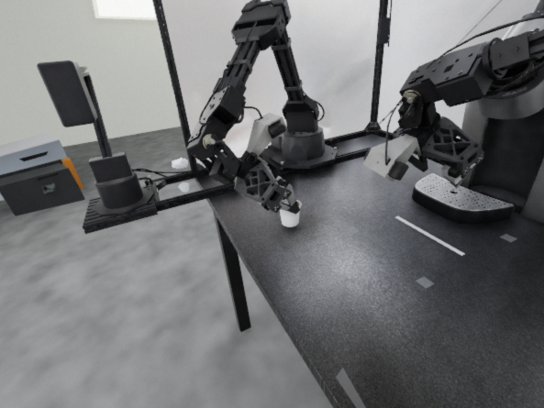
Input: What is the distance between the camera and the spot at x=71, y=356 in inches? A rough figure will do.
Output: Roughly 47 inches from the viewpoint.
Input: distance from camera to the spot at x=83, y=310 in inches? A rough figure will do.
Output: About 56 inches from the camera.
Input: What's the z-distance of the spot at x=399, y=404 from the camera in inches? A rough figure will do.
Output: Depth: 12 inches.
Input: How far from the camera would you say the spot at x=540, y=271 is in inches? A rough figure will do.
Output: It's about 17 inches away.
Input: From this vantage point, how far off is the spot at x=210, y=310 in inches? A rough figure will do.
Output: Maybe 53 inches.
